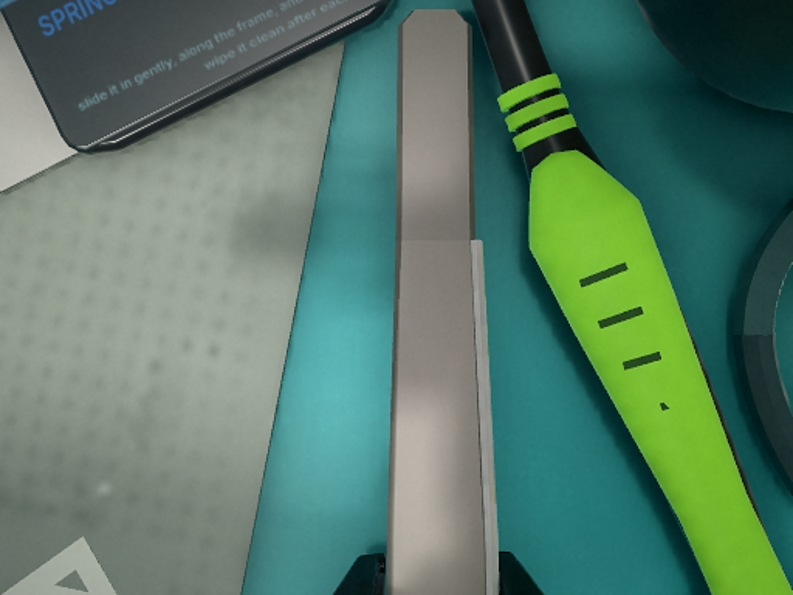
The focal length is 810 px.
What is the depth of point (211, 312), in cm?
12.7
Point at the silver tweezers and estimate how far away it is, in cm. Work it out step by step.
Position in the image: (446, 350)
Endpoints: (393, 302), (485, 302)
Apparent size = 485 − 393 = 92 px
Actual size ≈ 1.1 cm
Depth = focal length × actual size ÷ apparent size = 810 × 1.1 ÷ 92 = 9.7 cm
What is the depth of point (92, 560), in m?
0.127
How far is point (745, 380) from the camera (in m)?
0.123
